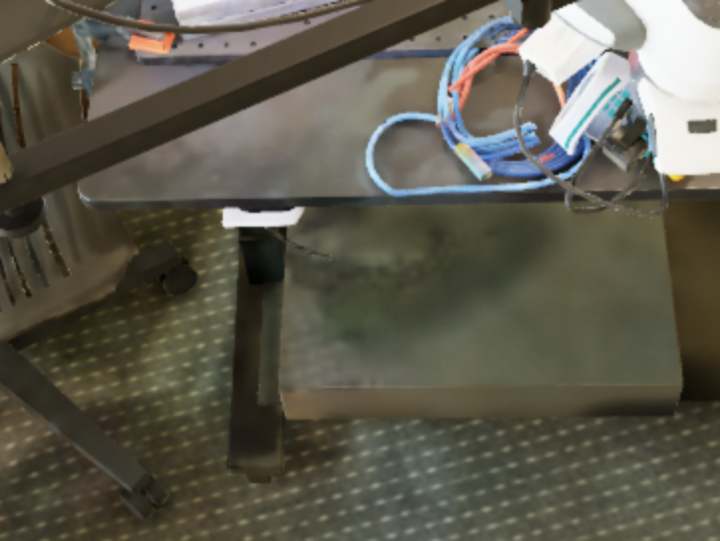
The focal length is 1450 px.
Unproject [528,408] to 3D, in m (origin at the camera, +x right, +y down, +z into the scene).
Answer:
(0.206, 0.170, 1.795)

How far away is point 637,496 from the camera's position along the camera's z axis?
1.850 m

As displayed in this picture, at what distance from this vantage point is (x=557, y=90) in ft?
4.330

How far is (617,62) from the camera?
1.231m

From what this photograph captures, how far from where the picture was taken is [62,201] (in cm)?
161.5

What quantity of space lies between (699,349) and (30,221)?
1.323m

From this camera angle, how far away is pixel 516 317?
5.881 feet

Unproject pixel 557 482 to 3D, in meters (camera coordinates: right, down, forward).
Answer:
(0.252, 0.270, 1.866)

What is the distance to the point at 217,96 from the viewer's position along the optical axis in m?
0.674

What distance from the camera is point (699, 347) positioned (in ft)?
6.093

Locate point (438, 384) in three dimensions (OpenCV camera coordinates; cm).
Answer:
(9.4, 13.7, 175.0)

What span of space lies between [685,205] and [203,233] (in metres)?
0.680

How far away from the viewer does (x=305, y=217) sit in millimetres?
1888

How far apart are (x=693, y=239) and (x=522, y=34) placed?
0.686 m

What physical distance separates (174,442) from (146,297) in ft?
0.767

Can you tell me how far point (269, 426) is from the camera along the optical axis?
1839 mm

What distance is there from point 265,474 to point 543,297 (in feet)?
1.372

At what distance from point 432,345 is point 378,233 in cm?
17.7
